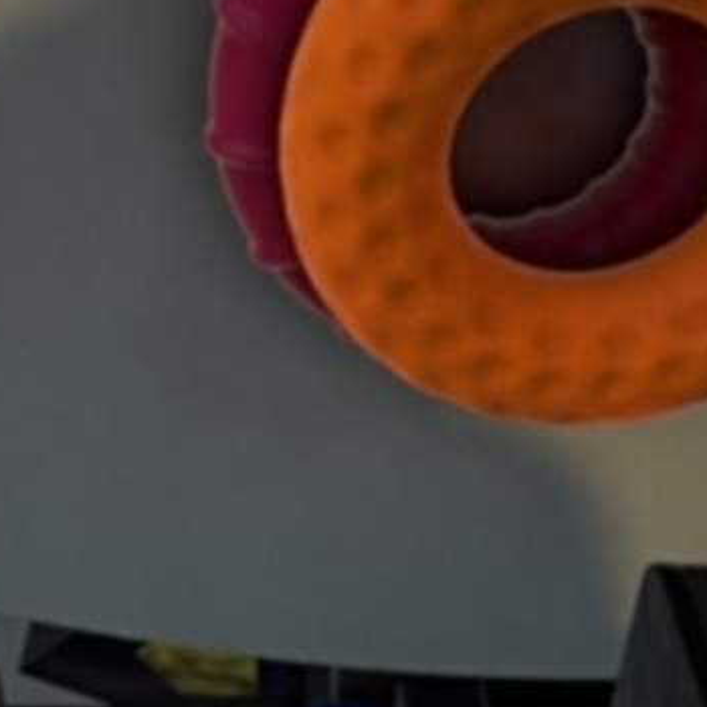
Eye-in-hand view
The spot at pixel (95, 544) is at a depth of 0.255 m.
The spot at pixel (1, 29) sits 0.193 m from the camera.
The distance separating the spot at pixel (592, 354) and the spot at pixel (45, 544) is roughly 0.133 m.
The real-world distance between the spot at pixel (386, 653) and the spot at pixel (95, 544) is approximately 0.072 m.
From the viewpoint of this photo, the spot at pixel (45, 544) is 0.254 m away.
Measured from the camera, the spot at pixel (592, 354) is 0.178 m away.
